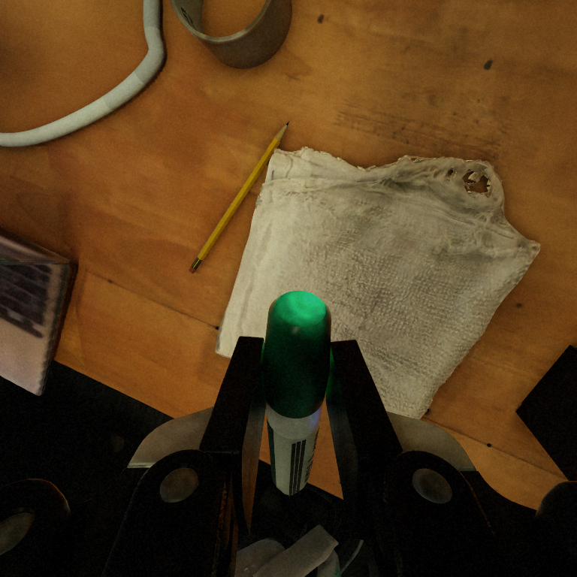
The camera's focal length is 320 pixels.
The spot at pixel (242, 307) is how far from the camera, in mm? 324
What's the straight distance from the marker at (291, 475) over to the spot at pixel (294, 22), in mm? 332
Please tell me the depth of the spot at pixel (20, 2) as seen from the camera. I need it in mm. 319
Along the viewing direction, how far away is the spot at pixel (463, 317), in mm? 274
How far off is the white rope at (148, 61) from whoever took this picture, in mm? 290
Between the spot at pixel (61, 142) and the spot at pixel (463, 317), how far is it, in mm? 446
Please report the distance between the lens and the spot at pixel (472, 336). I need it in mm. 275
